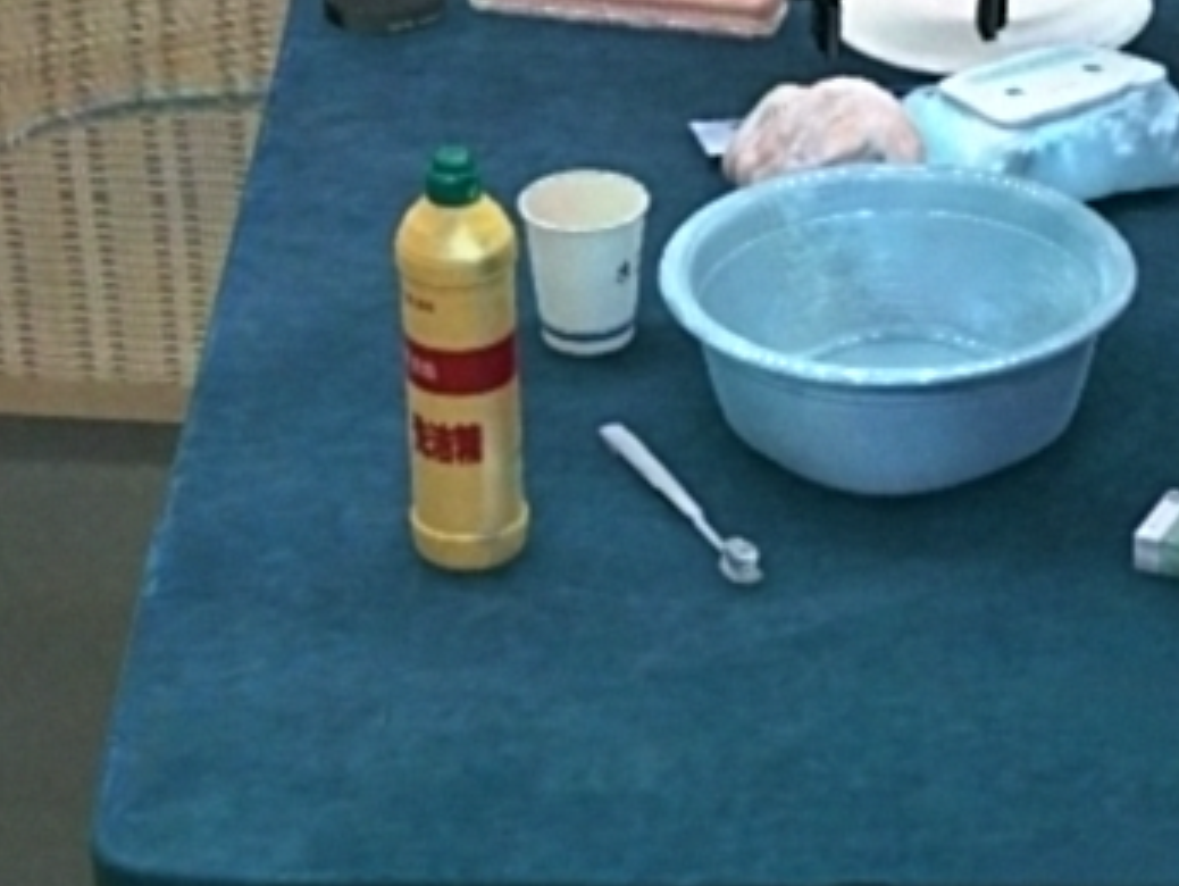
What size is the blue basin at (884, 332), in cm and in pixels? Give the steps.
Physical size: about 22.4 cm
Edges: (689, 328), (1104, 328)
Apparent size = 1104 - 689 = 415 px
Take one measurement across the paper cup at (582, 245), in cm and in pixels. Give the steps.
Physical size: about 10.7 cm
Edges: (582, 170), (582, 353)
Apparent size = 353 - 170 = 183 px
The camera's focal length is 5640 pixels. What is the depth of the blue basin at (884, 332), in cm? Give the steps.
Distance from the camera = focal length * physical size / apparent size = 5640 * 22.4 / 415 = 304.4 cm
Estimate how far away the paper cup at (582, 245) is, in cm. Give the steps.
Distance from the camera = focal length * physical size / apparent size = 5640 * 10.7 / 183 = 329.8 cm
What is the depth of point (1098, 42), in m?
3.56
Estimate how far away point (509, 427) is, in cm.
301.2
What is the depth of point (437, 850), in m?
2.82
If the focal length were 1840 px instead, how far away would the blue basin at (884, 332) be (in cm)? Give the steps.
Distance from the camera = focal length * physical size / apparent size = 1840 * 22.4 / 415 = 99.3 cm
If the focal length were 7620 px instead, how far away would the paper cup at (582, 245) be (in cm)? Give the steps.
Distance from the camera = focal length * physical size / apparent size = 7620 * 10.7 / 183 = 445.5 cm
